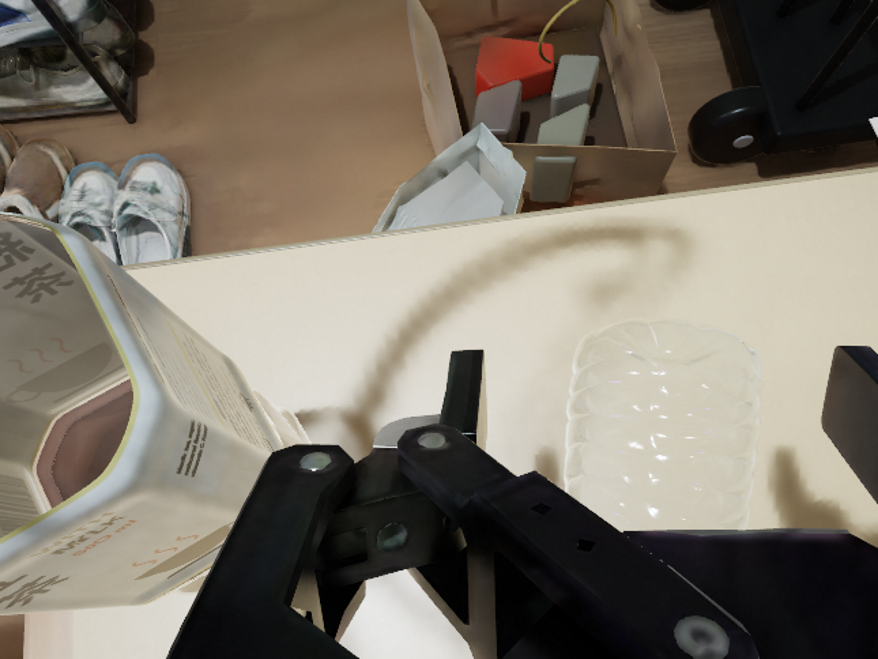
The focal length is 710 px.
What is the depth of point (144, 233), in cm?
109.2
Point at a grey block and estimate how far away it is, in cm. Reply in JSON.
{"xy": [546, 185], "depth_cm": 90.2}
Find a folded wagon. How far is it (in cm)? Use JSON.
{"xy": [784, 0], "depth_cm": 107.2}
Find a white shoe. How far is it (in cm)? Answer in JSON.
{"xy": [165, 194], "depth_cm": 108.4}
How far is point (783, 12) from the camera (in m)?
1.09
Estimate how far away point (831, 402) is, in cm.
16.2
